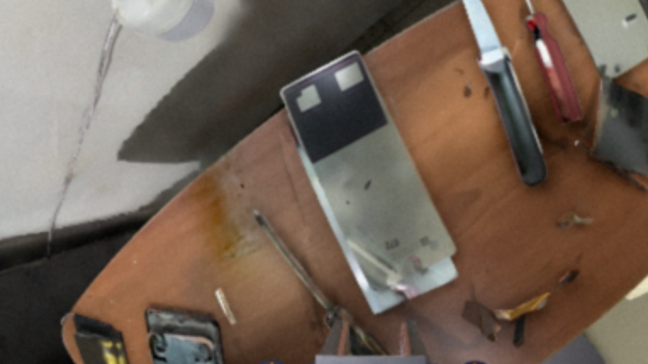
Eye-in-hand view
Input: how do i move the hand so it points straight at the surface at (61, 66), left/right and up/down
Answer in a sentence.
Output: The move is 12.9 inches to the left and 7.3 inches up.
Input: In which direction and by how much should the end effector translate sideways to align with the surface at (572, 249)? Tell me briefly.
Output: 5.9 inches to the right.
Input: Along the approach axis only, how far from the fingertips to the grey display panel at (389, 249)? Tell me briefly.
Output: Approximately 2.5 inches.
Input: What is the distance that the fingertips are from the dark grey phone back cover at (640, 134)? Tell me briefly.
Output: Around 9.7 inches, I'd say.
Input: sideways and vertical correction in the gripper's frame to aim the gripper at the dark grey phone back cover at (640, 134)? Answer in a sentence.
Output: In the gripper's own frame, pointing the fingers straight at the dark grey phone back cover at (640, 134) calls for a shift of 8.3 inches to the right and 4.5 inches up.
